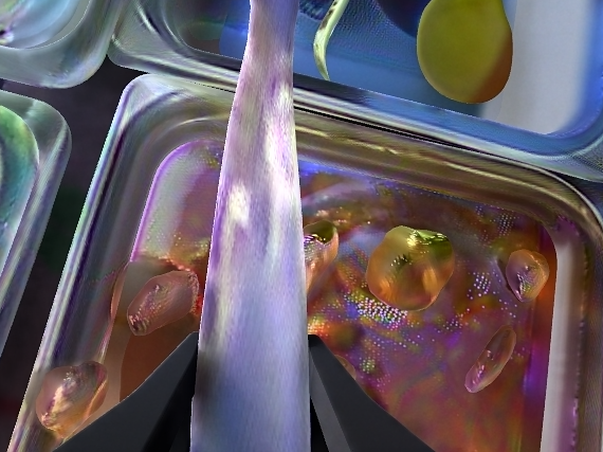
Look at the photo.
Relative to the end effector, the food chunk located at (527, 284) falls on the right.
Relative to where the gripper currently aims, the yellow-green spoon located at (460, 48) lies 5.1 inches to the right and 2.2 inches up.
The orange food chunk located at (415, 269) lies roughly 4.8 inches from the fingertips.
